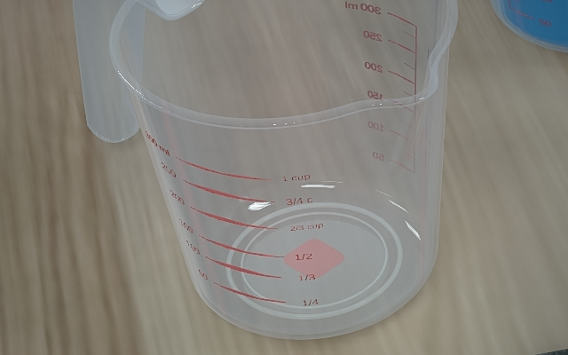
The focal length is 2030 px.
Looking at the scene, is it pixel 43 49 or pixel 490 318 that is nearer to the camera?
pixel 490 318

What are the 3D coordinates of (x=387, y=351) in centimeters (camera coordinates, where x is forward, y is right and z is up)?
(57.0, 2.9, -4.9)

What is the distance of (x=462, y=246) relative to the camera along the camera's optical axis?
1.977ft

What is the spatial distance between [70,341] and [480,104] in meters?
0.160

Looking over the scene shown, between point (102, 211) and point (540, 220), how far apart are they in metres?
0.136

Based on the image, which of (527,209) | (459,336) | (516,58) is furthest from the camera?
(516,58)

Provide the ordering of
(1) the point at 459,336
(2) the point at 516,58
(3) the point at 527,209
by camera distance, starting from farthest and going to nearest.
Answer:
(2) the point at 516,58
(3) the point at 527,209
(1) the point at 459,336

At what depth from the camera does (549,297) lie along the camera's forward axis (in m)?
0.580

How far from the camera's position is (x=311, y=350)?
57.4 centimetres

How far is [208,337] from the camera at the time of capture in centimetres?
58.3

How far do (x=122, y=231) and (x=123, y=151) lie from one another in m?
0.041

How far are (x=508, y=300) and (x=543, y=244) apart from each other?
26mm

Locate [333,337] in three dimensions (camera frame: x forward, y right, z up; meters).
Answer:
(0.577, 0.014, -0.045)

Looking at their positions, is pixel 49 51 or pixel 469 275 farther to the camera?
pixel 49 51

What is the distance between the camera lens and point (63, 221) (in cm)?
63.3

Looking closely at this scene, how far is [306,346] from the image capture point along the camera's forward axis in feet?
1.888

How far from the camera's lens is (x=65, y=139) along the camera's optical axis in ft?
2.190

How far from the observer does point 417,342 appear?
0.572 metres

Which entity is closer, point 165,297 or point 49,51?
point 165,297

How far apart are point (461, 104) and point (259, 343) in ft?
0.409

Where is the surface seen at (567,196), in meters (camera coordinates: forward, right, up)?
(0.615, 0.086, -0.006)

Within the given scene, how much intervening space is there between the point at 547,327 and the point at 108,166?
0.527ft

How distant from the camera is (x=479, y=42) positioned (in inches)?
26.99
